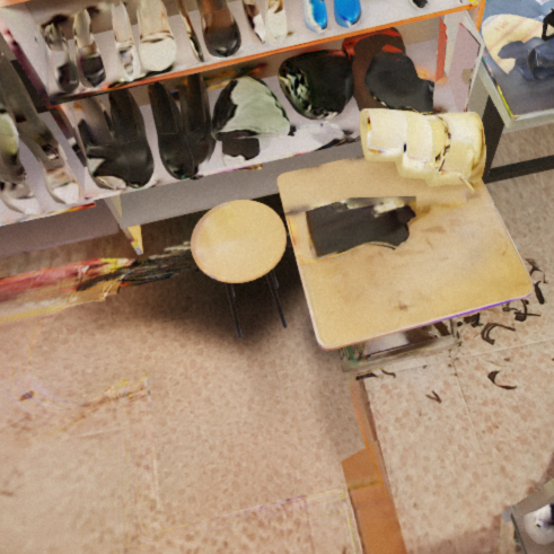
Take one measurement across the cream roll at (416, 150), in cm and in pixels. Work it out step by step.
Physical span ≈ 35.6 cm
Edge pixels: (362, 148), (486, 153)
Span in pixels = sqrt((486 - 362)^2 + (153 - 148)^2) = 124 px
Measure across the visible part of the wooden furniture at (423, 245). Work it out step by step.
Physical span ≈ 59.5 cm
Edge pixels: (300, 276), (504, 225)
Span in pixels = sqrt((504 - 300)^2 + (276 - 225)^2) = 210 px
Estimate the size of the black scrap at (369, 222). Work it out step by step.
Physical span ≈ 32.0 cm
Edge pixels: (307, 233), (416, 215)
Span in pixels = sqrt((416 - 307)^2 + (233 - 215)^2) = 110 px
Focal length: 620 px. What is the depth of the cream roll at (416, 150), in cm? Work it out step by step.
Depth = focal length * physical span / span in pixels = 620 * 35.6 / 124 = 178.0 cm
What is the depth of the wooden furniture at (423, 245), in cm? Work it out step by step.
Depth = focal length * physical span / span in pixels = 620 * 59.5 / 210 = 175.7 cm
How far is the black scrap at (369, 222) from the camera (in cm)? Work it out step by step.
Depth = focal length * physical span / span in pixels = 620 * 32.0 / 110 = 180.4 cm
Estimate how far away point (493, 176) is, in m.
2.32
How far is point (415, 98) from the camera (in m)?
1.77
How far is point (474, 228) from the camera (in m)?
1.75
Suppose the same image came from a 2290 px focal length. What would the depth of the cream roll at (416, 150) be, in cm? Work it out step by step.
Depth = focal length * physical span / span in pixels = 2290 * 35.6 / 124 = 657.5 cm
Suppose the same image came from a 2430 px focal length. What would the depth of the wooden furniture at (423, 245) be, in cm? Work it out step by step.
Depth = focal length * physical span / span in pixels = 2430 * 59.5 / 210 = 688.5 cm
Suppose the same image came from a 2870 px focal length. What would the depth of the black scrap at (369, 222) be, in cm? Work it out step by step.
Depth = focal length * physical span / span in pixels = 2870 * 32.0 / 110 = 834.9 cm
